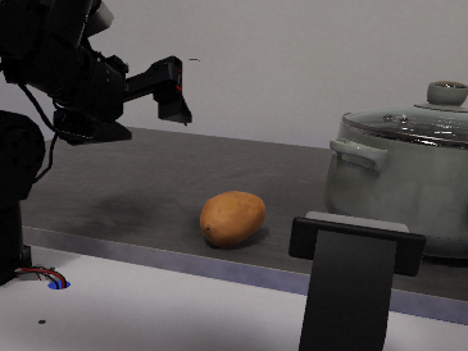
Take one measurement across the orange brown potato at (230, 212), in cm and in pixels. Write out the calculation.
Real size ~ 5.9 cm
Edge pixels: (221, 193), (244, 239)
Size in the image = sqrt((244 - 221)**2 + (239 - 193)**2) = 51 px
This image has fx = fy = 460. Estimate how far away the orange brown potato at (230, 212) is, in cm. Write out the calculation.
Distance from the camera = focal length * real size / size in the image = 460 * 5.9 / 51 = 53.2 cm
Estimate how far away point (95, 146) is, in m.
1.02
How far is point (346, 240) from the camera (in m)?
0.26
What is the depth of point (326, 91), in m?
1.13
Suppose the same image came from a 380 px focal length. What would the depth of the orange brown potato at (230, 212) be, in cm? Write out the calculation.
Distance from the camera = focal length * real size / size in the image = 380 * 5.9 / 51 = 44.0 cm
